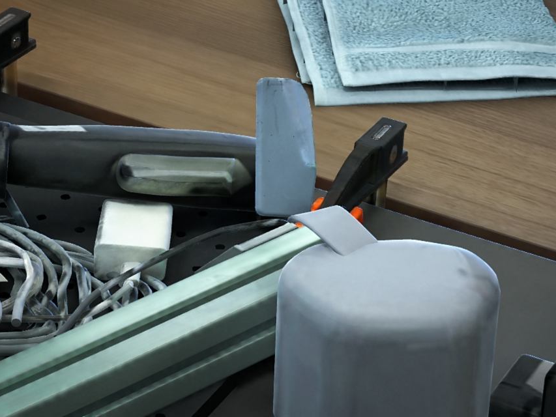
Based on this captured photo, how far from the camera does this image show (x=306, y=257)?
44.59 inches

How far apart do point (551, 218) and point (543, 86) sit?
0.510 ft

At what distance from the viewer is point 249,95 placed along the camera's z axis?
1488 millimetres

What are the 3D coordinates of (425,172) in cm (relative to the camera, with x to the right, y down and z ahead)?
(8.9, -2.1, 141.3)

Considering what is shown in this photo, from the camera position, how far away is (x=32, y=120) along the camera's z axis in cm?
144.1

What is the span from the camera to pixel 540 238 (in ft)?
4.441

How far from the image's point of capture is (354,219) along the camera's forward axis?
3.782 ft

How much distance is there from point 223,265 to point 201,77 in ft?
1.024

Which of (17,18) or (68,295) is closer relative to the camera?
(68,295)

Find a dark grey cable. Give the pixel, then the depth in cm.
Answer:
(146, 266), 123.4 cm

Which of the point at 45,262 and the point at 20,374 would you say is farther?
the point at 45,262

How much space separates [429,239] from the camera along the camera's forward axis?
4.383 feet

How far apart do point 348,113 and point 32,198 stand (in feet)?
0.765

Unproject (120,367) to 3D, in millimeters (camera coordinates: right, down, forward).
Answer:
(-77, 78, 1140)

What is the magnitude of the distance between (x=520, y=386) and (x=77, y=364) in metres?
0.230

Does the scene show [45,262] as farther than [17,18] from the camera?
No

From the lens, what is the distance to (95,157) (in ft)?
4.228

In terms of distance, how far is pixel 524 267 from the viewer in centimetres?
131.4
